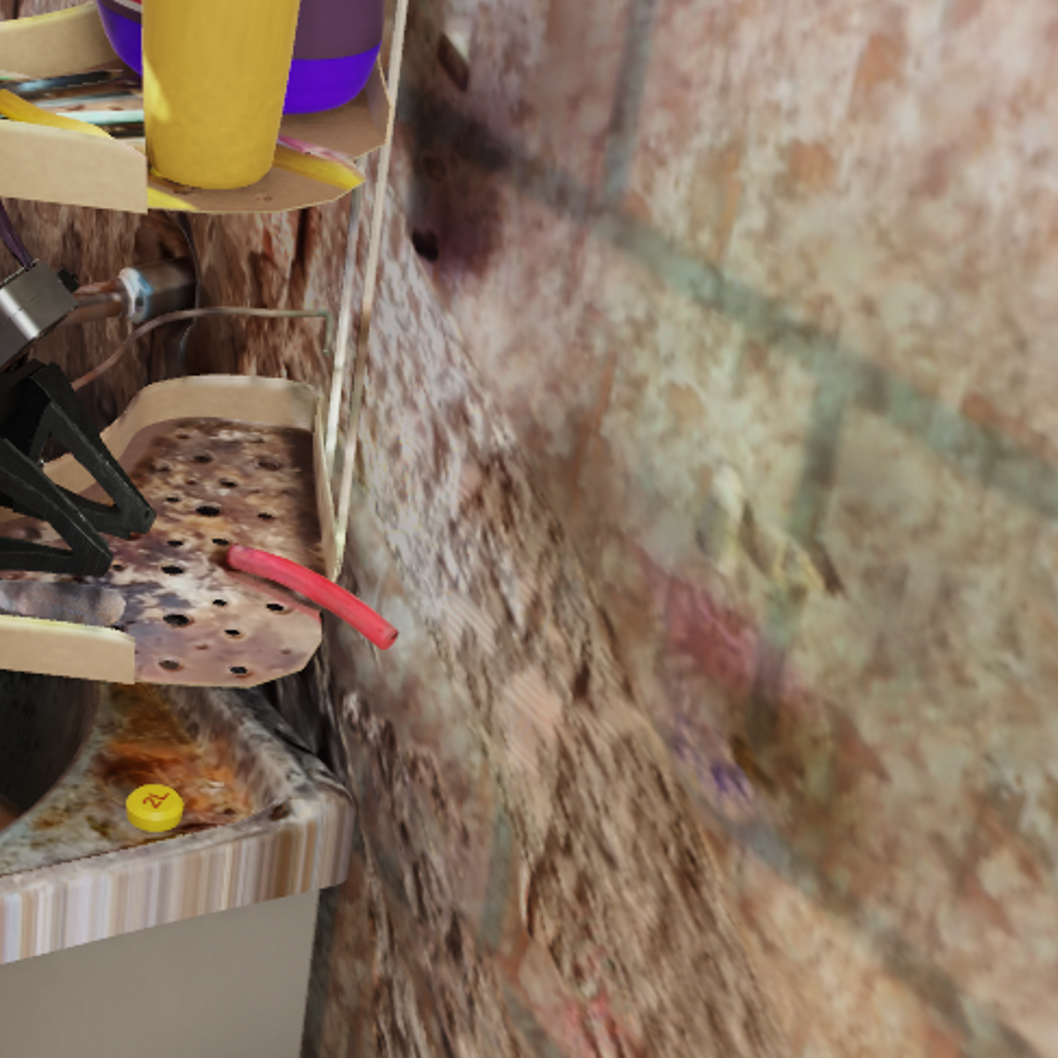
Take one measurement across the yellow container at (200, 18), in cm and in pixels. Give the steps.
True span ~ 5.7 cm
Edges: (141, 45), (292, 48)
Apparent span = sqrt((292 - 141)**2 + (48 - 45)**2) = 151 px
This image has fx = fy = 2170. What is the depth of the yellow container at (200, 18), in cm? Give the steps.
Depth = focal length * true span / apparent span = 2170 * 5.7 / 151 = 81.9 cm
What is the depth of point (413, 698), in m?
1.103
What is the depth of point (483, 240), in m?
0.980
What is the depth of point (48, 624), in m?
0.919
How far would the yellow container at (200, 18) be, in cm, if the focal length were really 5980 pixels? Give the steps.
Depth = focal length * true span / apparent span = 5980 * 5.7 / 151 = 225.7 cm
